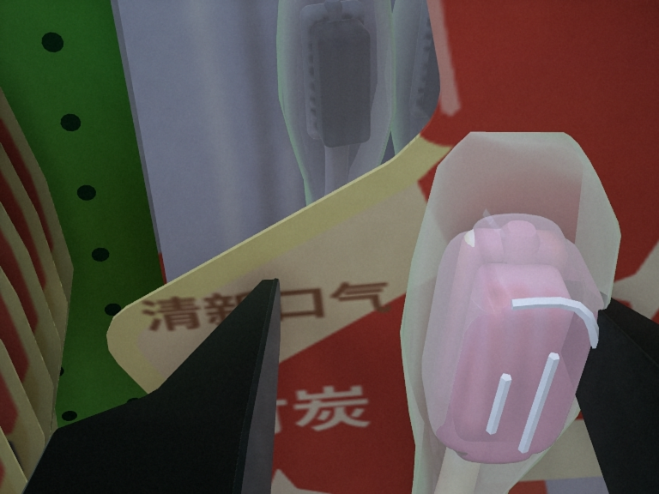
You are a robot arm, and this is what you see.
Q1. Tell me the distance from the viewpoint to pixel (144, 17). Give it in inches.
A1. The depth is 4.8 inches.

Q2. Now find how far pixel (184, 252) is from pixel (21, 195). Give it in inches.
A2. Roughly 2.9 inches.

Q3. How far does the camera sit from pixel (334, 332), in inches?
A3. Somewhere near 3.5 inches.

Q4. From where this photo was taken, how far away is pixel (181, 9), in inches?
A4. 4.8 inches from the camera.

Q5. Next: pixel (184, 252) or pixel (21, 195), which is closer to the camera?
A5. It looks like pixel (184, 252) is nearer.

Q6. need distance pixel (334, 332) to pixel (144, 17)
Give it in inches.
A6. roughly 2.6 inches

